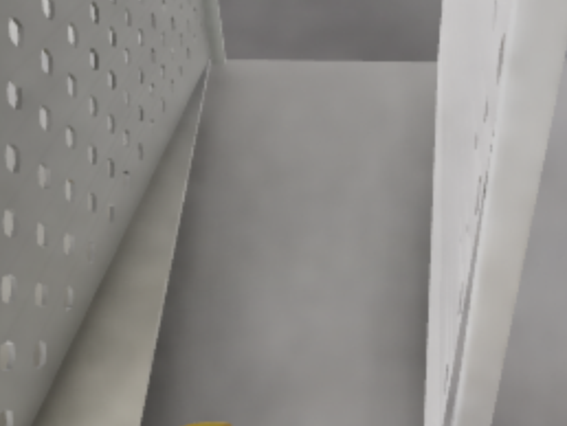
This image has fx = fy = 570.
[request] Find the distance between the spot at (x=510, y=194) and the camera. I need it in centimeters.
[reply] 7.8 centimeters
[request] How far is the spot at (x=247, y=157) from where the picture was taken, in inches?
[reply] 14.9 inches
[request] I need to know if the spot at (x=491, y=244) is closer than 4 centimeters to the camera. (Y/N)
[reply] N
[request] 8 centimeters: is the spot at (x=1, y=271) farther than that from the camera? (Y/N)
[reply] Y
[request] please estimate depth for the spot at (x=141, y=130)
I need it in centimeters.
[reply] 30.4 centimeters
